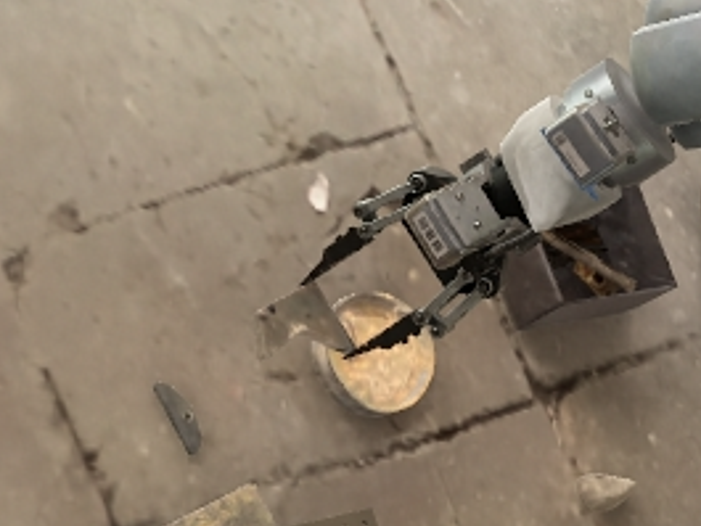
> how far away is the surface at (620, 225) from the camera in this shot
144.0 centimetres
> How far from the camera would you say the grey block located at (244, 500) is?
110.7 centimetres
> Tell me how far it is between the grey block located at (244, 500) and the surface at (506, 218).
23.9 centimetres
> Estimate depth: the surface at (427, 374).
128.4 centimetres
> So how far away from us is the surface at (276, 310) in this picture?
115.3 centimetres
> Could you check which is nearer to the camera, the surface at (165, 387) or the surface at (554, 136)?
the surface at (554, 136)
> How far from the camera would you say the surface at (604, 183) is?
108.2 centimetres
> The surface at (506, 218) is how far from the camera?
110.0 centimetres
